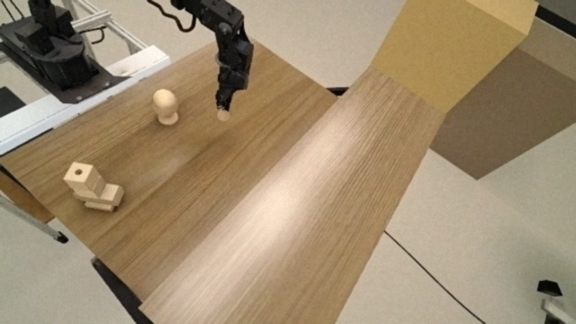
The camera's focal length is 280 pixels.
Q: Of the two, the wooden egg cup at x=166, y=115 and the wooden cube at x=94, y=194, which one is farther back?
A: the wooden egg cup
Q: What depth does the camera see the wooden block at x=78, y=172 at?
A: 42.9 centimeters
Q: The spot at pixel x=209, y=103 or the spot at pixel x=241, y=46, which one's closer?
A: the spot at pixel x=241, y=46
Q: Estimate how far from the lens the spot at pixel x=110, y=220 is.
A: 49.0 centimeters
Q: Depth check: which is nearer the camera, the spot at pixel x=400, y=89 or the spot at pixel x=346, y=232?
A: the spot at pixel x=346, y=232
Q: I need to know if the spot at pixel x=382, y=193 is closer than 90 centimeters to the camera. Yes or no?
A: yes
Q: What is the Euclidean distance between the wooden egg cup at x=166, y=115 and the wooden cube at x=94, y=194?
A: 20.4 centimeters
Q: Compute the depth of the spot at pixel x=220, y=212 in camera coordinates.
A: 53.8 centimeters
